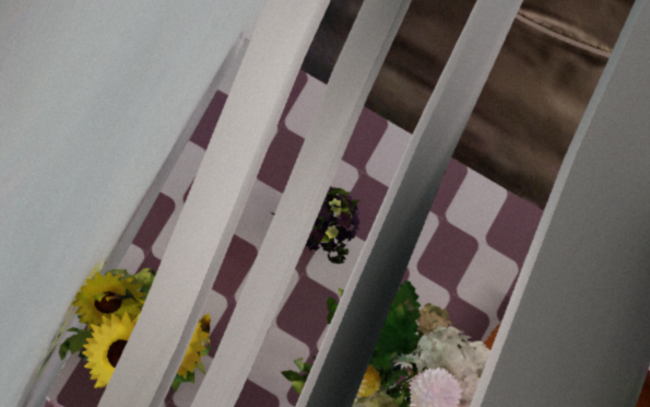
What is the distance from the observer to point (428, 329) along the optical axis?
4265mm

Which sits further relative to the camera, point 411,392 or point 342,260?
point 342,260

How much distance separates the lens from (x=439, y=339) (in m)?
4.163

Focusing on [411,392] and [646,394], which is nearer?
[411,392]

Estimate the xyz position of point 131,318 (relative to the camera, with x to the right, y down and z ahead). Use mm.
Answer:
(-276, 165, 4350)

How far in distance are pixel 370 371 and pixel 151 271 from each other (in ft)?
1.465

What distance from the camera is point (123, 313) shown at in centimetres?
434.8

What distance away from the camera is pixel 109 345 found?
169.81 inches

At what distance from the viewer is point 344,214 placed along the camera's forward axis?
172.78 inches

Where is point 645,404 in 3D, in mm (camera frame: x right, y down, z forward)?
(471, 295, 4491)

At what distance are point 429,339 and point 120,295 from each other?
47.8 cm

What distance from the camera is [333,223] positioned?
14.377 feet

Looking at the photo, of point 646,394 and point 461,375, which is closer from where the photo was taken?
point 461,375

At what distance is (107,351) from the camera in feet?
14.149

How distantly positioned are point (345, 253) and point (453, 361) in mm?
314

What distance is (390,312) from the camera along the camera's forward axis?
13.681 feet

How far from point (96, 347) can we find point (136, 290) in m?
0.138

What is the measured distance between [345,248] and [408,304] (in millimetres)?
197

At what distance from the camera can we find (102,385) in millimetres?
4311

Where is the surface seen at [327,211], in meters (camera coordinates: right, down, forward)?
(0.003, 0.012, 4.380)

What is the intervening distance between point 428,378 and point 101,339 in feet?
1.605
